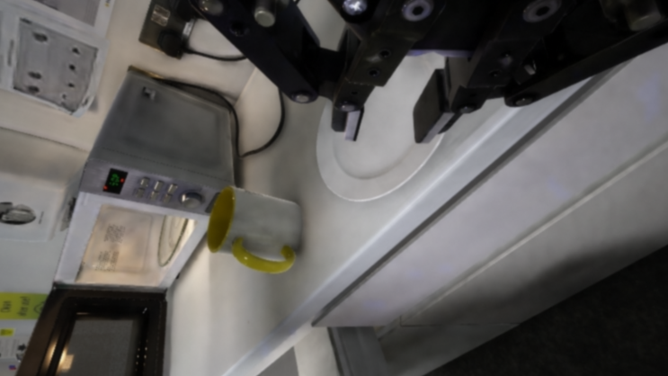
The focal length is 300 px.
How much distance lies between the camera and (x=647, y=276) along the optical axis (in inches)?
31.28

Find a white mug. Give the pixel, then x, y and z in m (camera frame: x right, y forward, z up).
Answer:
[249,214], at (-0.100, 0.342, -0.028)

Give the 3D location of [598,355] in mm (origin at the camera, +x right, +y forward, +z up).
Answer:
(671, 833, -422)

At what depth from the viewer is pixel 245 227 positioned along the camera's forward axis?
1.107 feet

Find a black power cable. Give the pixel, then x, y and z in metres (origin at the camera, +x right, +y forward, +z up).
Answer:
[220, 96], at (-0.281, 0.700, 0.227)

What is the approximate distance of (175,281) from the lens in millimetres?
787

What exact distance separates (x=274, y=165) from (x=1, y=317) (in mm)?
1402

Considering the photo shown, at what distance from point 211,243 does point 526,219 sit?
1.260ft

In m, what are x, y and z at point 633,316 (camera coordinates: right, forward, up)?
(0.733, 0.800, -0.309)

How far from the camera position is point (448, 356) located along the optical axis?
2.943ft

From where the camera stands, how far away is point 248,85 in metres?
0.731

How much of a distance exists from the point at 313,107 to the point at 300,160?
85mm

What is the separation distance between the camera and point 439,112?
0.127 m

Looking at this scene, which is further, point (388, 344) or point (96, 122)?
point (96, 122)

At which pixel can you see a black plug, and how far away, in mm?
[168,37], 583 mm

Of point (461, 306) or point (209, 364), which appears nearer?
point (209, 364)

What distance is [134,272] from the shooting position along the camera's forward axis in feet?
2.451

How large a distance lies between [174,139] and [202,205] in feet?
0.449

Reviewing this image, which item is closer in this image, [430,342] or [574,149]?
[574,149]

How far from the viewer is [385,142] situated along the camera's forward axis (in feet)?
0.988
